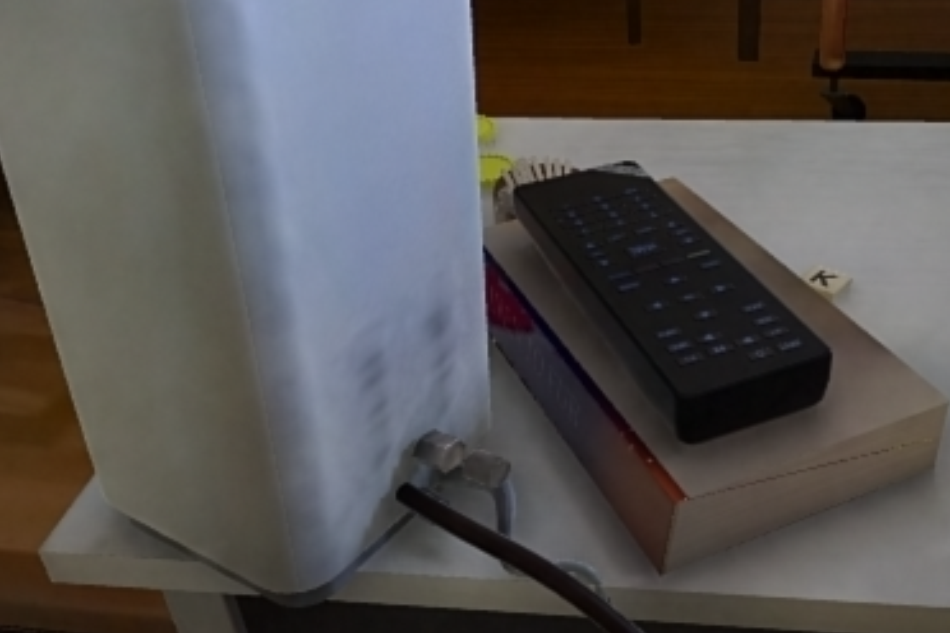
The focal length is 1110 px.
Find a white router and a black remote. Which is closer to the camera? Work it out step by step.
White router: at (215, 67), depth ≈ 24.3 cm
Black remote: at (723, 358), depth ≈ 34.9 cm
Depths: 24.3 < 34.9
Closer to the camera: white router
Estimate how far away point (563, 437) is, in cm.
40.0
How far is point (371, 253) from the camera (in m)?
0.301
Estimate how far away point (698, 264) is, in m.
0.396
